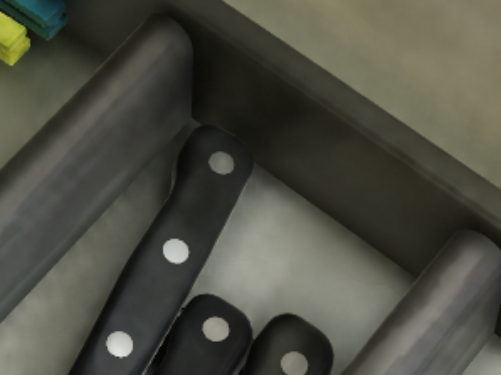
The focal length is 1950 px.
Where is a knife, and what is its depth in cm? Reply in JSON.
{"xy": [209, 155], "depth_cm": 57.8}
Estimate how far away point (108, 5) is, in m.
0.598
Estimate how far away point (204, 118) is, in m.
0.599
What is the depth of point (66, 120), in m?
0.561
